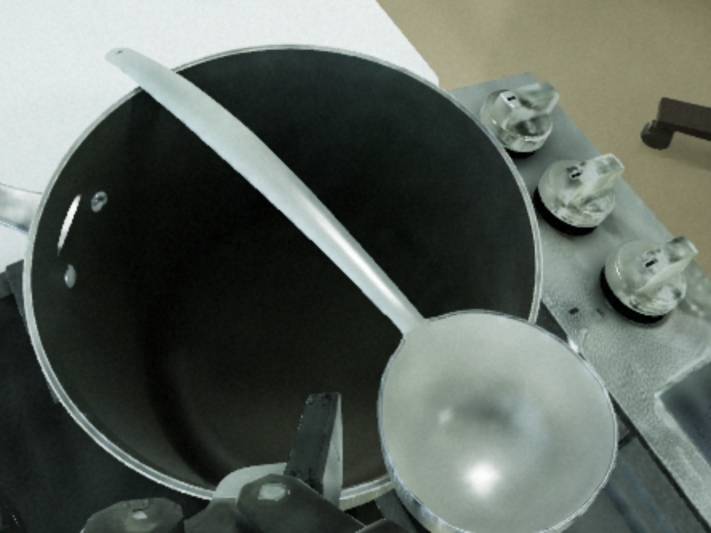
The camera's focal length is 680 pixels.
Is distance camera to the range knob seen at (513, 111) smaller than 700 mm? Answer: Yes.
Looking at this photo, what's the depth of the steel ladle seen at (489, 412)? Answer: Around 226 mm.
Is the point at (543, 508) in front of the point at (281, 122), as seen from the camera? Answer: Yes.
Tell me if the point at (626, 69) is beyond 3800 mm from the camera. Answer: No.
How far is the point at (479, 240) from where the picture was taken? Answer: Around 317 mm.
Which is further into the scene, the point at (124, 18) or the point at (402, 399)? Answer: The point at (124, 18).
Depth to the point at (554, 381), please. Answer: Around 212 mm.
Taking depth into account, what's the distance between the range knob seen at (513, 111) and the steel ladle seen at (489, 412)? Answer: Around 274 mm.
